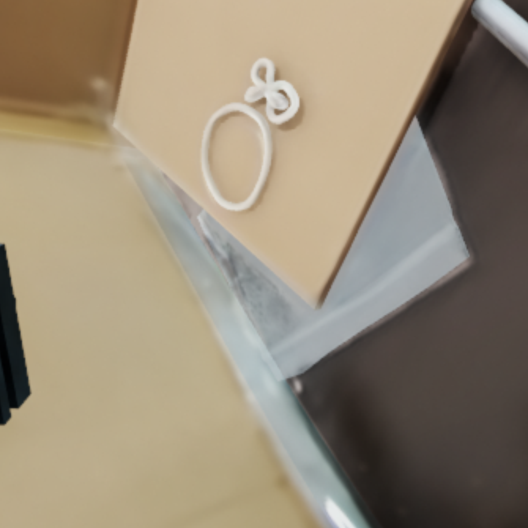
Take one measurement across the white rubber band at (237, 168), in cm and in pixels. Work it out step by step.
Real size ≈ 4.4 cm
Endpoints: (237, 102), (237, 211)
Apparent size = 211 - 102 = 109 px
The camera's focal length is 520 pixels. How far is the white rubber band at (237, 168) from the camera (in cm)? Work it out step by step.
Depth = focal length * real size / apparent size = 520 * 4.4 / 109 = 21.0 cm
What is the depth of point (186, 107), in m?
0.247
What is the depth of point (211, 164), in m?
0.237
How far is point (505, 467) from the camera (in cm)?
16.1
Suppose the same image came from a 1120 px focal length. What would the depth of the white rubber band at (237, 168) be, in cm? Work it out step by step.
Depth = focal length * real size / apparent size = 1120 * 4.4 / 109 = 45.2 cm
